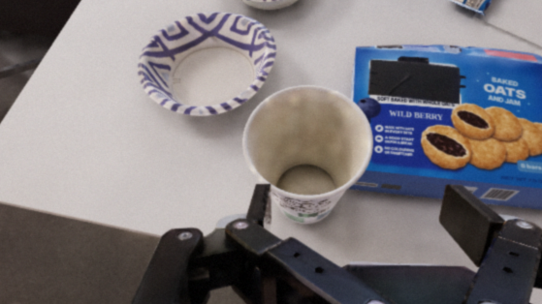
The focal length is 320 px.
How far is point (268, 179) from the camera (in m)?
0.280
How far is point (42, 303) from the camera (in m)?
1.019
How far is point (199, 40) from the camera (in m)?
0.390
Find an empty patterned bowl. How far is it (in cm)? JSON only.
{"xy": [228, 57], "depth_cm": 39.2}
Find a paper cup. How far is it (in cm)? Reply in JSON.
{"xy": [327, 138], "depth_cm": 27.6}
